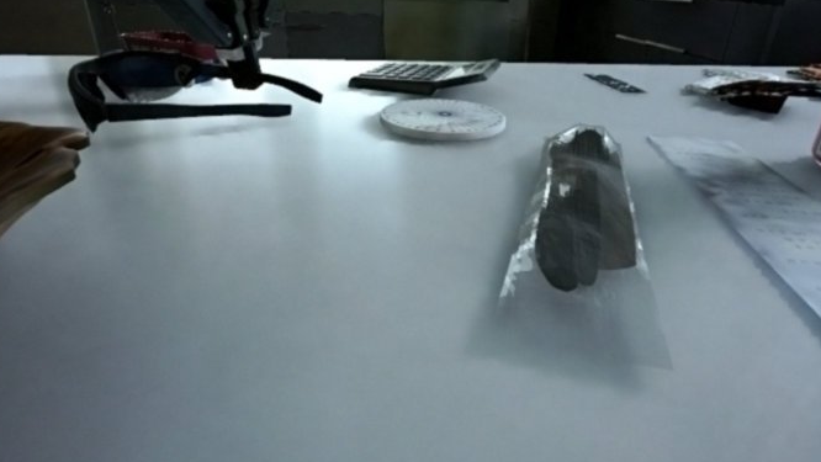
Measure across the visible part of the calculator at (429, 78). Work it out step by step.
True span ~ 14.7 cm
Edges: (348, 81), (490, 76)
Apparent span = sqrt((490 - 348)**2 + (81 - 76)**2) = 142 px
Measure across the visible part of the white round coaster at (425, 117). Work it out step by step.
True span ~ 10.0 cm
Edges: (379, 120), (505, 120)
Apparent span = 505 - 379 = 126 px
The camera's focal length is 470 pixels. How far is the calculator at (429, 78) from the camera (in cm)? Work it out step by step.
Distance from the camera = focal length * true span / apparent span = 470 * 14.7 / 142 = 48.7 cm
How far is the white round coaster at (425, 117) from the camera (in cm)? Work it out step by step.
Distance from the camera = focal length * true span / apparent span = 470 * 10.0 / 126 = 37.3 cm
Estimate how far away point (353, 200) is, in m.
0.249
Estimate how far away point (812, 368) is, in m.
0.153
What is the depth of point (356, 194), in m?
0.256
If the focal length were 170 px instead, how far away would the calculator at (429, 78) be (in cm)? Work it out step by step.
Distance from the camera = focal length * true span / apparent span = 170 * 14.7 / 142 = 17.6 cm
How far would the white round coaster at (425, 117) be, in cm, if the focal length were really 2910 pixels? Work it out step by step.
Distance from the camera = focal length * true span / apparent span = 2910 * 10.0 / 126 = 231.0 cm
